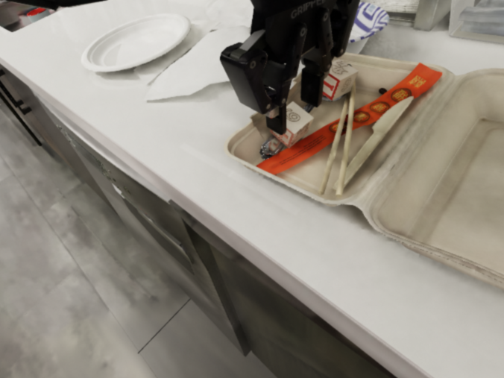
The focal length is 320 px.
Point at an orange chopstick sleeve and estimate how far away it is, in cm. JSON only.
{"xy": [377, 106], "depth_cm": 35.2}
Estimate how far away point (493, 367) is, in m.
0.194
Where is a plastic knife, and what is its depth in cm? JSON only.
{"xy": [394, 111], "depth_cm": 33.7}
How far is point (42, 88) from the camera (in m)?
0.609
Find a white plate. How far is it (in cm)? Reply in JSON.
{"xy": [155, 33], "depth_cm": 67.6}
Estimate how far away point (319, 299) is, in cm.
24.8
